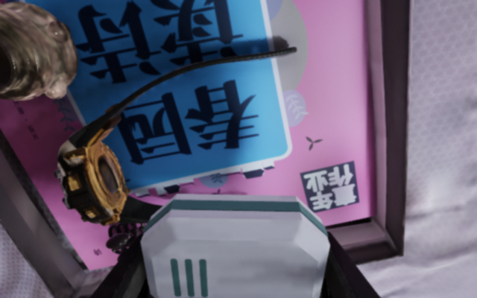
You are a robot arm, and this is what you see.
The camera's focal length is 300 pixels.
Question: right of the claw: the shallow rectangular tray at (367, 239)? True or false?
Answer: true

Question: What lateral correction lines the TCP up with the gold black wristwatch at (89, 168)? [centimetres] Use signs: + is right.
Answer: -7.2

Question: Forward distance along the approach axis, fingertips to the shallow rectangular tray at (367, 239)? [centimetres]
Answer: 4.9

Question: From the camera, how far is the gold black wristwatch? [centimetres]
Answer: 14.5

